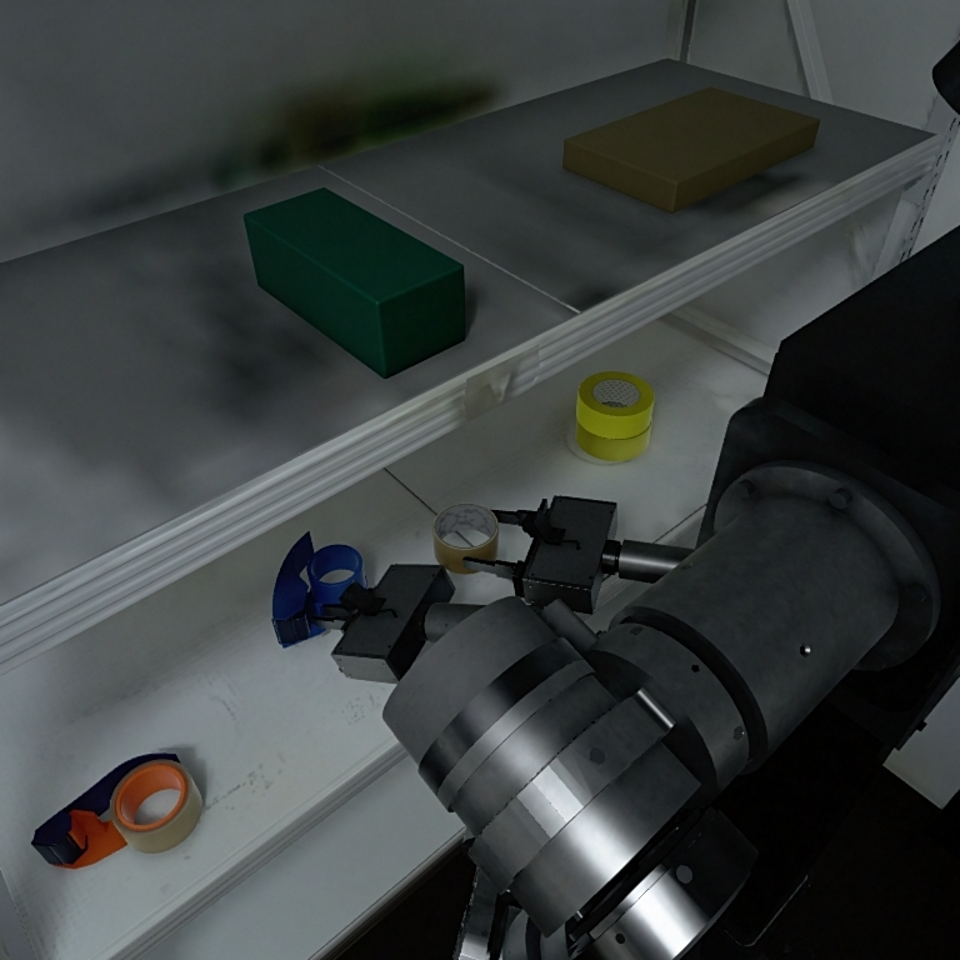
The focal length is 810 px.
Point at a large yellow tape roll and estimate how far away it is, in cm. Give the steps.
Position in the image: (604, 425)
Edge pixels: (577, 401), (652, 408)
Apparent span = √((652 - 577)² + (408 - 401)²) = 75 px
Actual span ≈ 12.1 cm
Distance from the camera = focal length · actual span / apparent span = 810 · 12.1 / 75 = 130.7 cm
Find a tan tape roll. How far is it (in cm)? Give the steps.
Position in the image: (461, 511)
Edge pixels: (465, 502), (465, 574)
Apparent span = 574 - 502 = 72 px
Actual span ≈ 9.7 cm
Distance from the camera = focal length · actual span / apparent span = 810 · 9.7 / 72 = 109.1 cm
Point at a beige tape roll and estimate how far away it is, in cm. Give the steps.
Position in the image: (186, 821)
Edge pixels: (136, 767), (175, 846)
Apparent span = √((175 - 136)² + (846 - 767)²) = 88 px
Actual span ≈ 9.6 cm
Distance from the camera = focal length · actual span / apparent span = 810 · 9.6 / 88 = 88.4 cm
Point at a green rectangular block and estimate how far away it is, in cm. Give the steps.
Position in the image: (325, 258)
Edge pixels: (316, 328), (392, 226)
Apparent span = √((392 - 316)² + (328 - 226)²) = 127 px
Actual span ≈ 11.8 cm
Distance from the camera = focal length · actual span / apparent span = 810 · 11.8 / 127 = 75.3 cm
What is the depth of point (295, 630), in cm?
103.8
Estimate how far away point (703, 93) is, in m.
1.141
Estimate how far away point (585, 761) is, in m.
0.339
